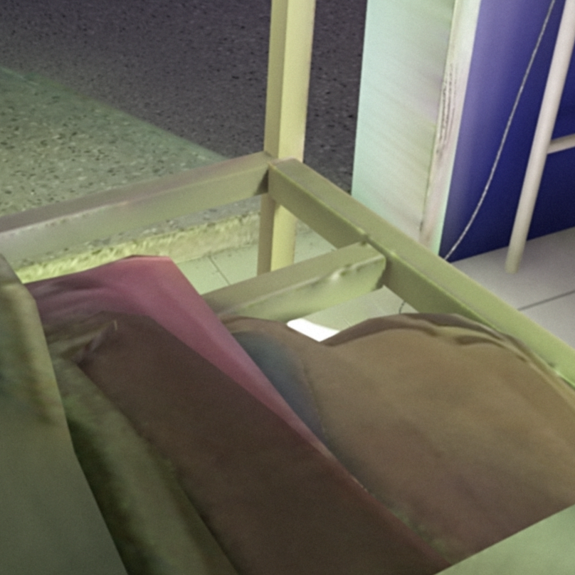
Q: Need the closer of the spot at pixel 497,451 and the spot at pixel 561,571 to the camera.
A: spot at pixel 561,571
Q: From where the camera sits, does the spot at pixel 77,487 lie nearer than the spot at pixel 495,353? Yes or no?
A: Yes
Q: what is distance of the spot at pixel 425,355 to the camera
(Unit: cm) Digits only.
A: 25.7
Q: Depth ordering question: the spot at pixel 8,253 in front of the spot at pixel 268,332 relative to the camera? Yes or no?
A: No
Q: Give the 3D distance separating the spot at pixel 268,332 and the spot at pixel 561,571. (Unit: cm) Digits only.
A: 15.8
